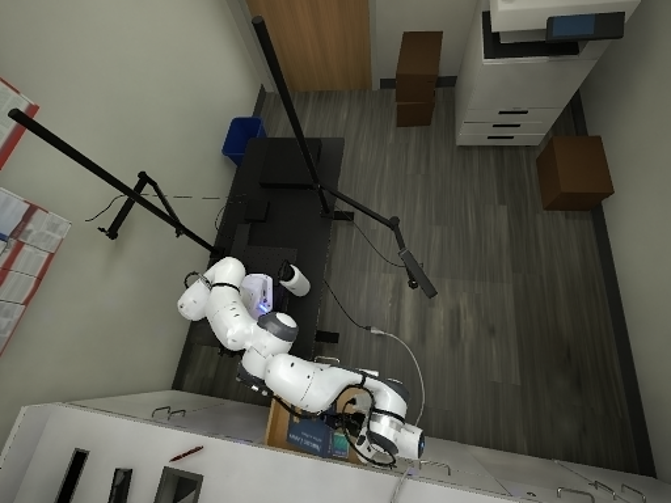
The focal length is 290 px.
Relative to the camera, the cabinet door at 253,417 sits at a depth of 1.50 m.
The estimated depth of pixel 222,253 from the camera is 1.50 m.
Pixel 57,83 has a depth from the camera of 1.18 m.
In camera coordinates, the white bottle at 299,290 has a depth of 1.27 m.
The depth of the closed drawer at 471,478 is 1.05 m.
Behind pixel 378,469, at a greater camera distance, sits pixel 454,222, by 1.17 m.
